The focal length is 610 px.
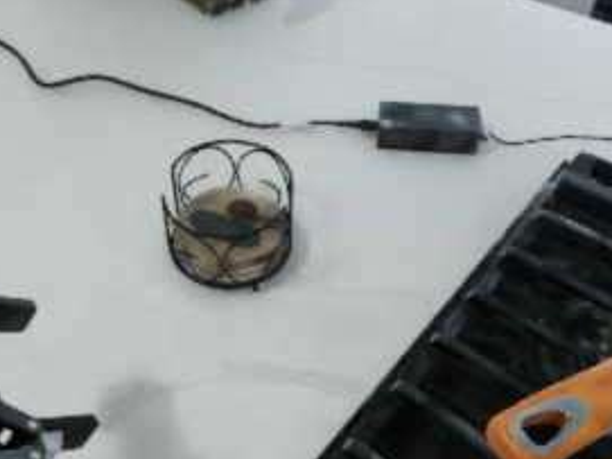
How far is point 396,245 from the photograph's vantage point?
0.591 m

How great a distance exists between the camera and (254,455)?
0.438 m

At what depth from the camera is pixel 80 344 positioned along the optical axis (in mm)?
494

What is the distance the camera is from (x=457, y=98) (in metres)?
0.765

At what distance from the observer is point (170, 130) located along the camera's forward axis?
70.1 centimetres

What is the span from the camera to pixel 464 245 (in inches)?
23.43

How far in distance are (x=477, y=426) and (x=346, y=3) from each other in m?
0.661

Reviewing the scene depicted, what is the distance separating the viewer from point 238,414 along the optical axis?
45.9cm

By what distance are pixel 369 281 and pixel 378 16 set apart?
0.492 m

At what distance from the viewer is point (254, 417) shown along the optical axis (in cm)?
45.9

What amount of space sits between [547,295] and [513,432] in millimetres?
344

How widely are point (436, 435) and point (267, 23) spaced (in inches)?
24.52

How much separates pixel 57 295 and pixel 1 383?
0.305ft

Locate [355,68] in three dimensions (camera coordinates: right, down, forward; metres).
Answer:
(0.060, -0.205, 0.803)

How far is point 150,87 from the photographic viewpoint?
29.91 inches

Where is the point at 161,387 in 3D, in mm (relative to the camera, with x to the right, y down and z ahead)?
(-116, 126, 471)

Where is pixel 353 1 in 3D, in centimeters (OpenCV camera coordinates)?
(6.5, -33.8, 93.2)
